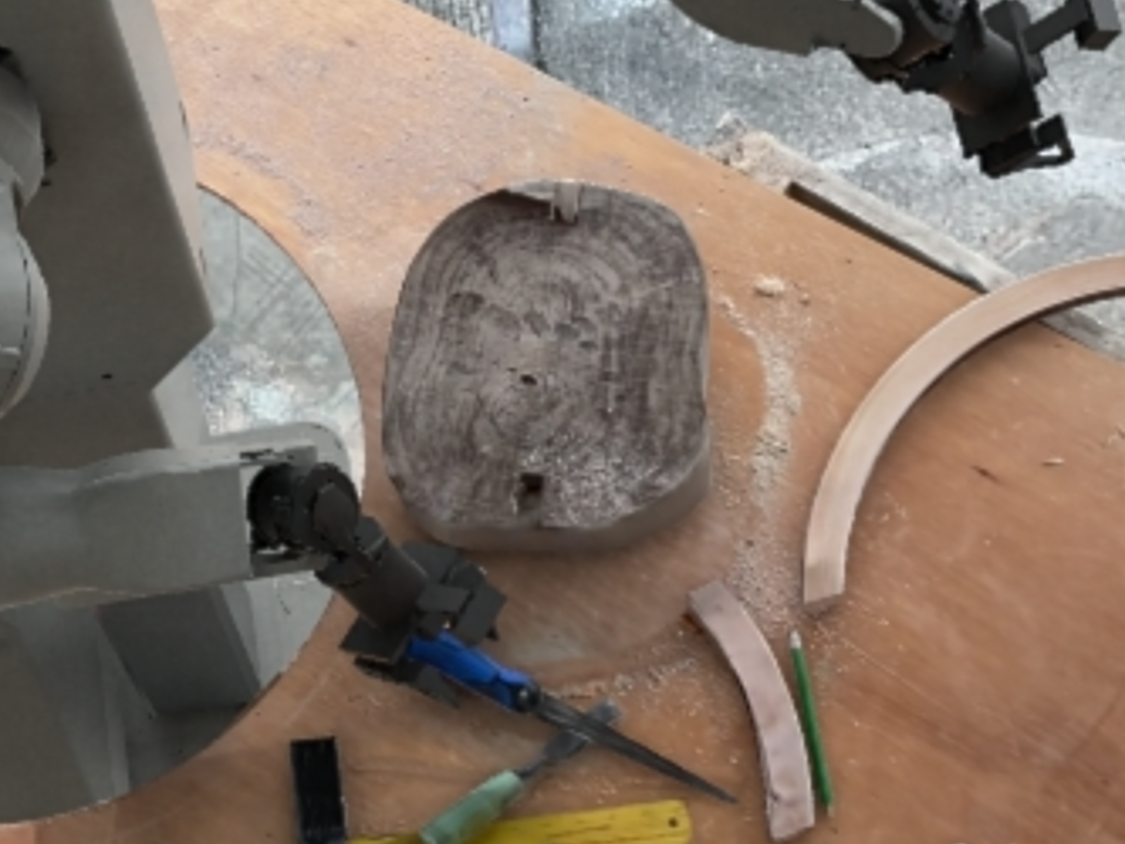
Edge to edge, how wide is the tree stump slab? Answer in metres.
Probably around 0.26m.

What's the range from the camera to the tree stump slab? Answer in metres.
It's 1.89m away.

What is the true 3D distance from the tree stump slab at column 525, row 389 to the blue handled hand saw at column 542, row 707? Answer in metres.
Roughly 0.26m in a straight line.

